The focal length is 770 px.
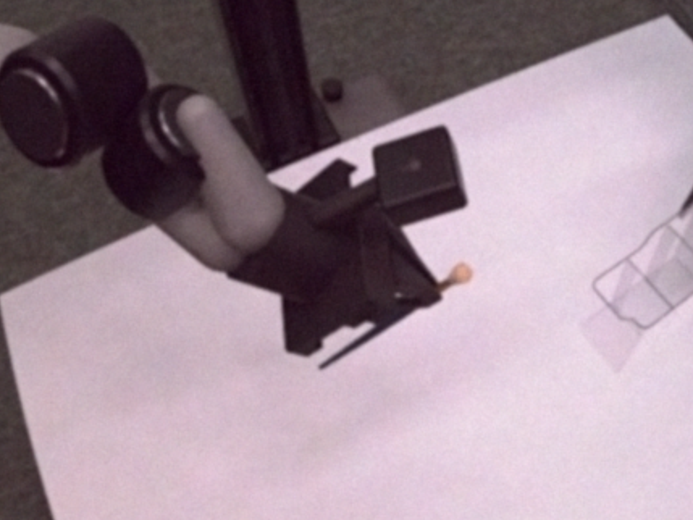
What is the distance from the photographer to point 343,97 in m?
1.36

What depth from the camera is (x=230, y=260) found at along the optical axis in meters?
0.41

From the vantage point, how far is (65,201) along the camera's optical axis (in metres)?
1.57

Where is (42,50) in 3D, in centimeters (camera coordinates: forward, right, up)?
(33.3, -14.4, 9.2)

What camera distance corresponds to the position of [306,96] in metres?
1.10

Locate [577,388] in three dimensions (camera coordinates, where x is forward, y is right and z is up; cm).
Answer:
(61.9, 19.0, -11.0)

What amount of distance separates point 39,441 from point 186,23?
53.76 inches

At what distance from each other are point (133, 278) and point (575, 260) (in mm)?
411

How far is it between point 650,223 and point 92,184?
1229 millimetres

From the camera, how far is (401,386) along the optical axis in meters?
0.64

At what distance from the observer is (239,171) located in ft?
1.25

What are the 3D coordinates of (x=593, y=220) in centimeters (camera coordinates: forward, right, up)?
(69.4, 23.0, 3.6)

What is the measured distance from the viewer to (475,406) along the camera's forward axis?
0.62m

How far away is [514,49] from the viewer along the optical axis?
5.431 ft

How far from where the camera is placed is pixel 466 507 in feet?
1.91
